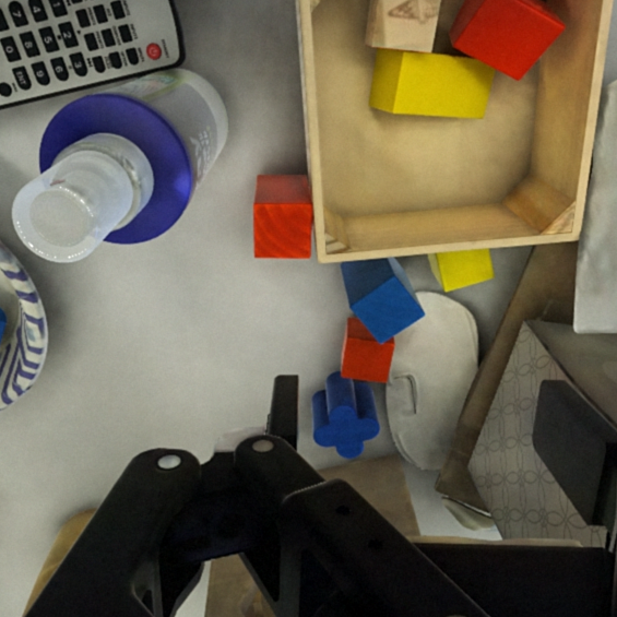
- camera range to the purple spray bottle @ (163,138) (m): 0.186
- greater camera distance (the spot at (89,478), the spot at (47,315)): spot at (89,478)
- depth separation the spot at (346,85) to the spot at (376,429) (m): 0.057
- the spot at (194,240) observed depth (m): 0.348
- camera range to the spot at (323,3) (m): 0.292
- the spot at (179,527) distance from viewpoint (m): 0.110
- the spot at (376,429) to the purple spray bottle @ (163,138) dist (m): 0.240
